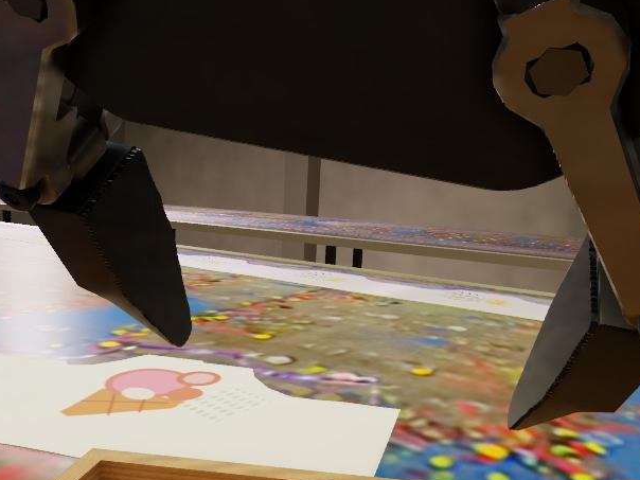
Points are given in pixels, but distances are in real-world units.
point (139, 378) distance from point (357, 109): 334 millimetres.
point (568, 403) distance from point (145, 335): 416 millimetres.
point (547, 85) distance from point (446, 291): 730 millimetres.
